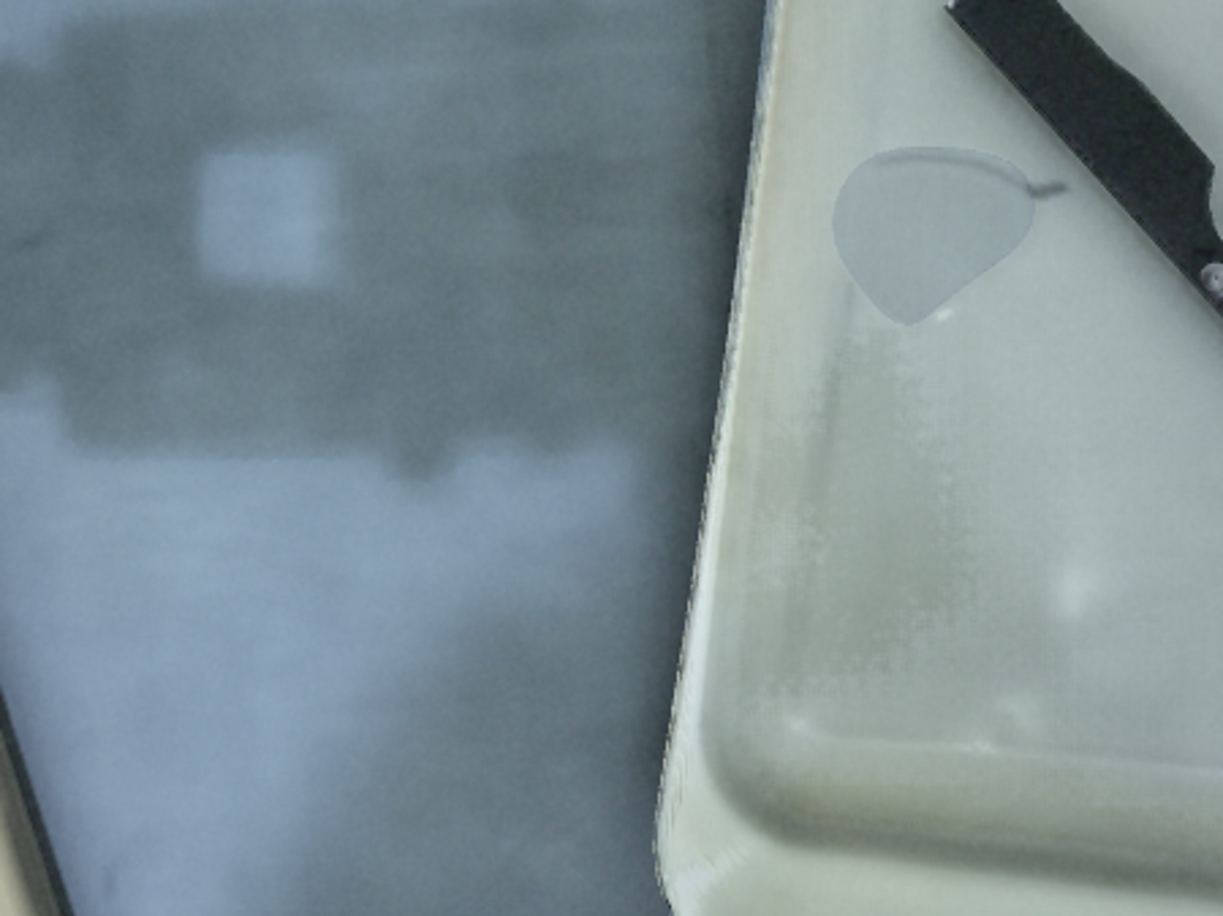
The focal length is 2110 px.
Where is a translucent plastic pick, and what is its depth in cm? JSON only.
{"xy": [919, 218], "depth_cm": 19.2}
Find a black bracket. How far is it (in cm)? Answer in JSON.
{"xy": [1153, 194], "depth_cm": 19.1}
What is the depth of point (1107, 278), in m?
0.194
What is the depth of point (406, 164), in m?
0.198
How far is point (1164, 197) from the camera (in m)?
0.191
